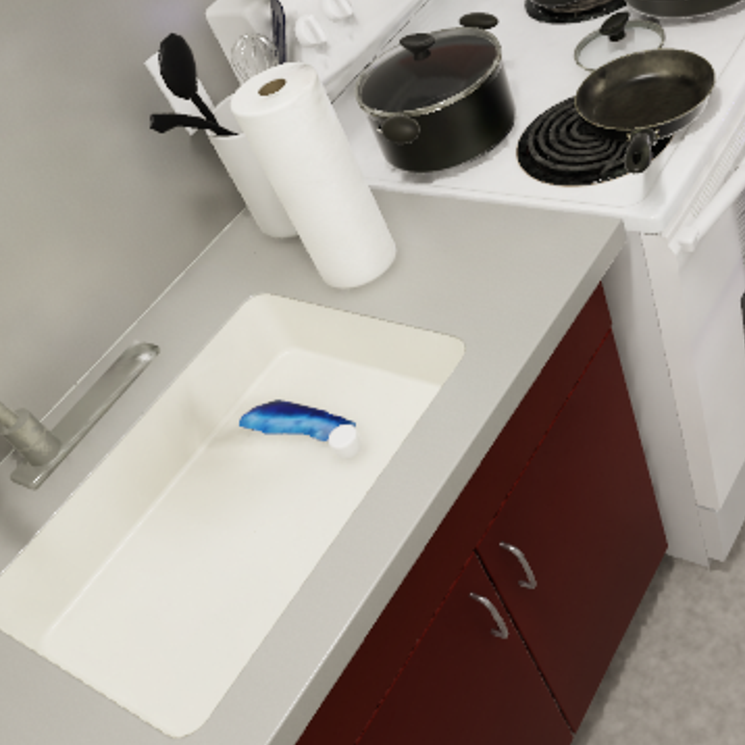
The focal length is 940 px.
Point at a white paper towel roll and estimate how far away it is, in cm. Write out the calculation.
Location: (327, 219)
Edges: (263, 70), (369, 282)
Size in the image = √((369 − 263)² + (282 − 70)²) = 237 px
Physical size ≈ 30.0 cm
Distance from the camera = focal length × physical size / size in the image = 940 × 30.0 / 237 = 119.0 cm
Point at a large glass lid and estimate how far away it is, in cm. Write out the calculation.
Location: (452, 71)
Edges: (354, 94), (500, 45)
Size in the image = √((500 − 354)² + (94 − 45)²) = 154 px
Physical size ≈ 22.7 cm
Distance from the camera = focal length × physical size / size in the image = 940 × 22.7 / 154 = 138.6 cm
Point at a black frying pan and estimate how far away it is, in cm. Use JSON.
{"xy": [650, 109], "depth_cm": 135.3}
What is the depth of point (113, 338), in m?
1.365
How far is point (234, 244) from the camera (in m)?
1.454
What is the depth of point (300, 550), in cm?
116.5
